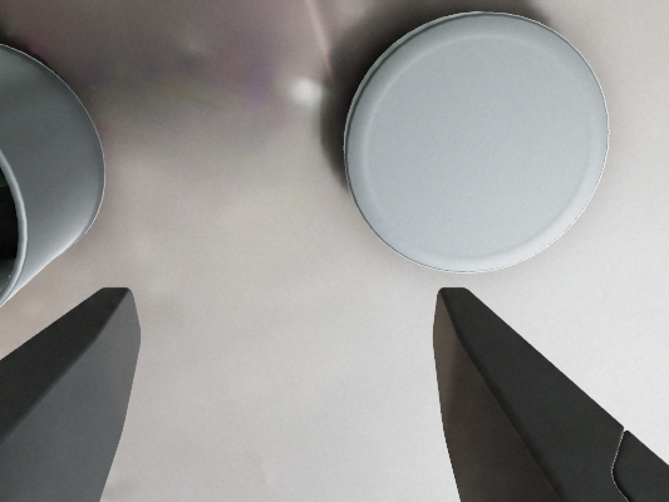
Find the depth of the round grey lid at (434, 160). [m] Format: JSON
=> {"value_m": 0.152}
how far away is the point at (201, 113) from the camera in this shot
[m] Format: JSON
=> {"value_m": 0.158}
Which of these two is further from the camera: the point at (516, 23), the point at (269, 461)? Format: JSON
=> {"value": "point at (269, 461)"}
Is the point at (206, 360) nearer than 0.4 m to the camera or not? Format: JSON
=> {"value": true}
